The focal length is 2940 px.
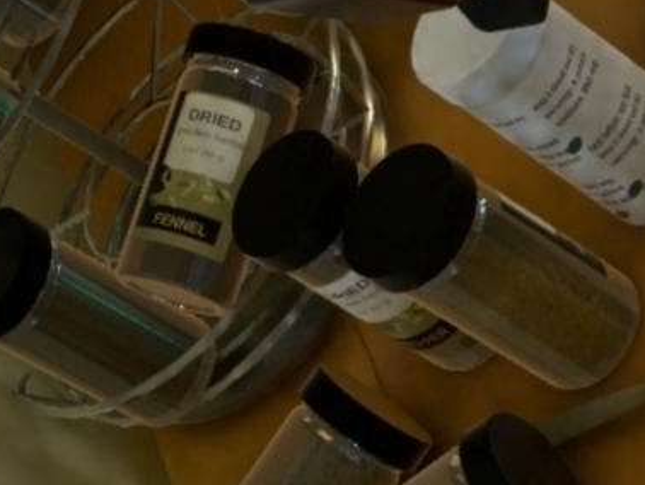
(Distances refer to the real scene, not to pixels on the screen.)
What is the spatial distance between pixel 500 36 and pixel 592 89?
0.036 meters

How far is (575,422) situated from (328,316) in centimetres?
13.6

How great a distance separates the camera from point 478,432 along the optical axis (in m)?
0.834

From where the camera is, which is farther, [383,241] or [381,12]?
[383,241]

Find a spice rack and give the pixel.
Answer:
(120, 226)

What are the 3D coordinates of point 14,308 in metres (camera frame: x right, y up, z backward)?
(-0.096, -0.021, -0.920)

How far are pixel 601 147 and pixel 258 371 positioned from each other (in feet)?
0.576

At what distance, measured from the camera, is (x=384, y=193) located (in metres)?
0.842

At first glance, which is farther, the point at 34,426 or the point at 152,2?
the point at 152,2

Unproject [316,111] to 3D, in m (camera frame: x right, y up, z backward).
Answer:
(-0.002, 0.045, -1.015)

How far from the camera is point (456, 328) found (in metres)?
0.899

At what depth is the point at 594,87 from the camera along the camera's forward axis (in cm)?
84.8

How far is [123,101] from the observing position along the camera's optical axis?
44.61 inches

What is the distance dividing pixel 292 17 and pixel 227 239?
0.170 m

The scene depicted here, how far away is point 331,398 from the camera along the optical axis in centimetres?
89.2

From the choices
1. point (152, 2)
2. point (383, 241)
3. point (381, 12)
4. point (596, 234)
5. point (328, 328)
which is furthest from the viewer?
point (152, 2)

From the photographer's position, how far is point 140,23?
1150 mm

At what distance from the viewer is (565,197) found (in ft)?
3.028
